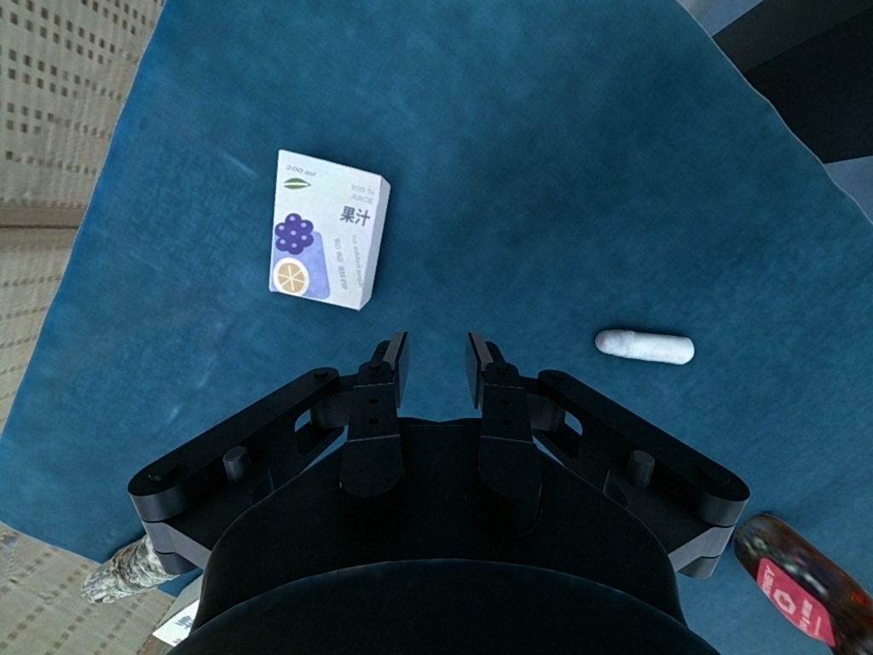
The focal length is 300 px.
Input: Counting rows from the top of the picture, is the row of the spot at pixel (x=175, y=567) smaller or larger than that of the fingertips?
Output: Larger
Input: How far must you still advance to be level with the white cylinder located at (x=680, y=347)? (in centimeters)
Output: 8.3 cm
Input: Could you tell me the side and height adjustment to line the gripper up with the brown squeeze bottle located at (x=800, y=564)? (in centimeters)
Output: Right 32.8 cm and down 22.9 cm
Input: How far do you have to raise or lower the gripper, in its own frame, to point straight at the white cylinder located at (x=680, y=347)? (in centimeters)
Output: Down 3.3 cm
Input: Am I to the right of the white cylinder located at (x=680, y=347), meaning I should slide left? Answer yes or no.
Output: No
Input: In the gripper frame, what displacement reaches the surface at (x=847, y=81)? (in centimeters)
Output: Right 35.3 cm, up 17.4 cm and forward 17.7 cm
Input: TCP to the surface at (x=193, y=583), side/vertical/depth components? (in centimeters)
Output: Left 26.8 cm, down 31.5 cm and forward 7.9 cm
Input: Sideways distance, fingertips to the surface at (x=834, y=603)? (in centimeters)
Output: Right 32.6 cm
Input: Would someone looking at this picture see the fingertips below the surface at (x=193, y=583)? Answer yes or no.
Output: No
